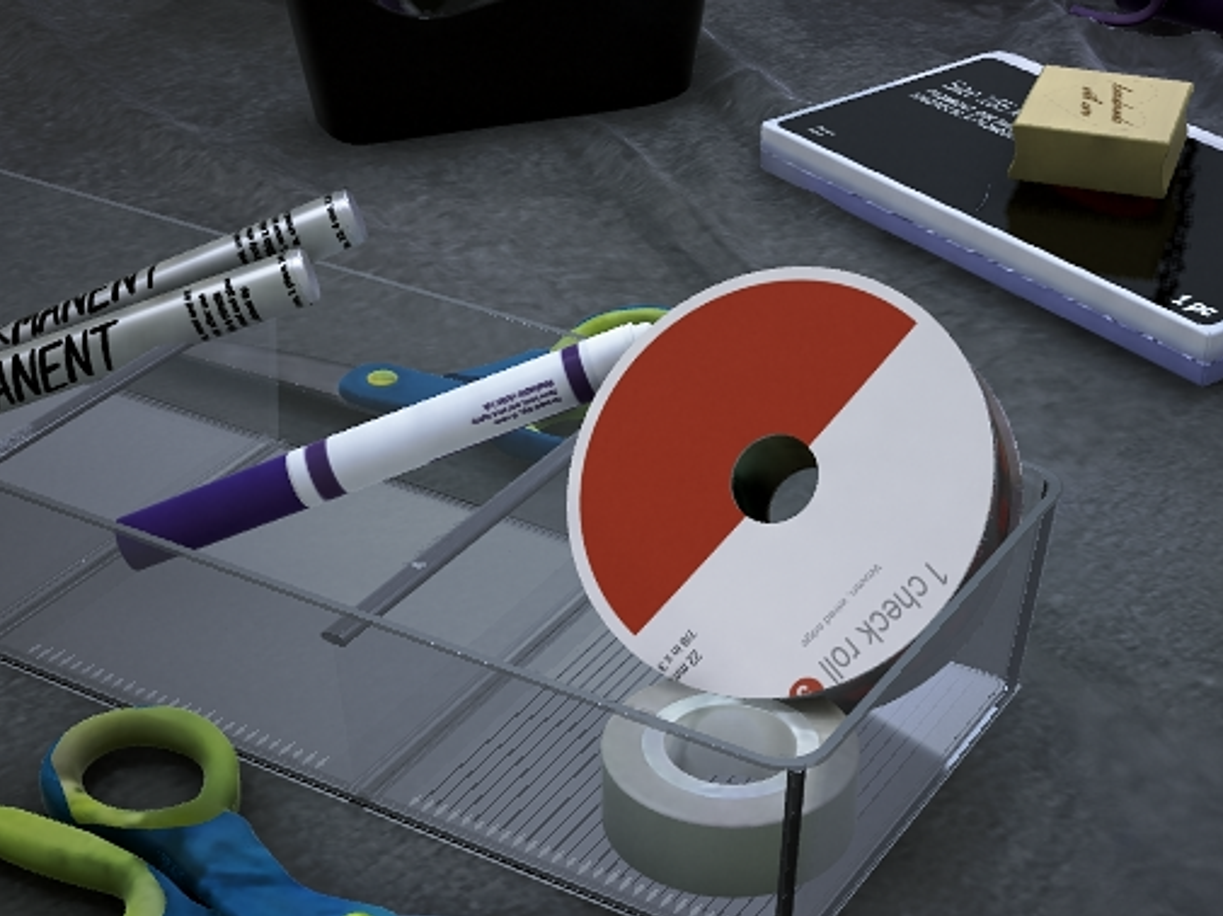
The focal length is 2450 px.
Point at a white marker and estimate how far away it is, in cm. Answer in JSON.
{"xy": [352, 454], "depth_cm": 58.2}
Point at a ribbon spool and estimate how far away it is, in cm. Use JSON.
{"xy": [923, 527], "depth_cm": 51.7}
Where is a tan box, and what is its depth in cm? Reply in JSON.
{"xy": [1074, 110], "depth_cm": 75.8}
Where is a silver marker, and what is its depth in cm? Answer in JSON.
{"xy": [180, 311], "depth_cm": 60.5}
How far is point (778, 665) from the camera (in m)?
0.521
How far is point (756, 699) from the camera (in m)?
0.521
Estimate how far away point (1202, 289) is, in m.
0.705
